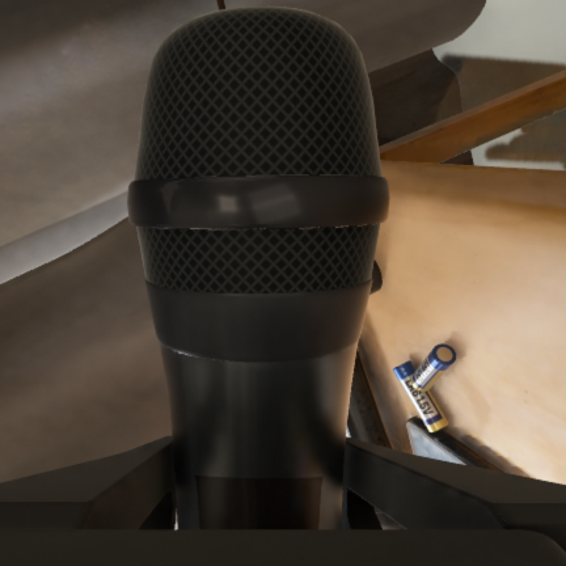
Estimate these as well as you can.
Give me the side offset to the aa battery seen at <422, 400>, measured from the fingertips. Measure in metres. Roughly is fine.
right by 0.13 m
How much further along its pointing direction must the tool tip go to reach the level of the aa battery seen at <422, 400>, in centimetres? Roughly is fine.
24 cm
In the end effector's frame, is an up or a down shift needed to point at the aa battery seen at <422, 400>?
down
